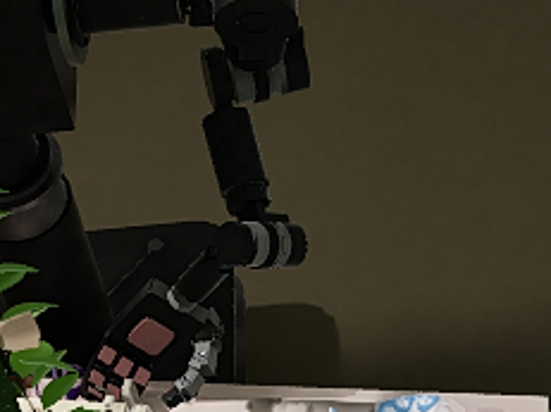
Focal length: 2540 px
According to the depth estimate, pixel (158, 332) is 3.99 meters from the camera.
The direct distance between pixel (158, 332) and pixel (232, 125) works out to 0.35 meters.
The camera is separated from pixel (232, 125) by 3.93 meters.
